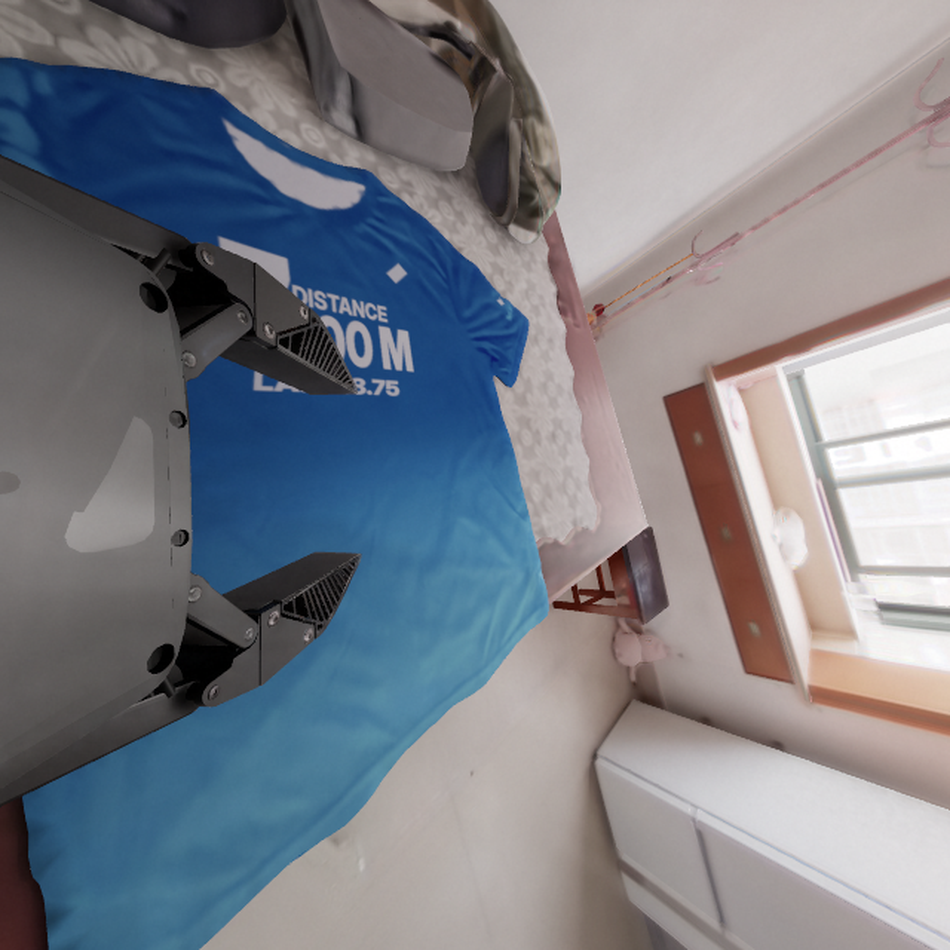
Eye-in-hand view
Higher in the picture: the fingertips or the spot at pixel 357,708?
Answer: the fingertips
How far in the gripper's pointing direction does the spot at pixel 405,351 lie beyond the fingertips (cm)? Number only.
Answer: 23.0
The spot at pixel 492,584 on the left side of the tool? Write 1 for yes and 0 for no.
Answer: 0
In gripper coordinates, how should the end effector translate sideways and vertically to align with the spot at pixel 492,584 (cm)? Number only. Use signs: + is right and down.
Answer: [7.9, 15.4]
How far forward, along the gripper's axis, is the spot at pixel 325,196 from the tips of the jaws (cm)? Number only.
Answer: 19.5
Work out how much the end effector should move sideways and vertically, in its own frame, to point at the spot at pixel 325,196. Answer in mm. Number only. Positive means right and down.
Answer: [-125, -340]
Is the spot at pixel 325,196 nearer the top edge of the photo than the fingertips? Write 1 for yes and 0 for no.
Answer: 1
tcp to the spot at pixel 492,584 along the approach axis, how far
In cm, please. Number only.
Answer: 25.0
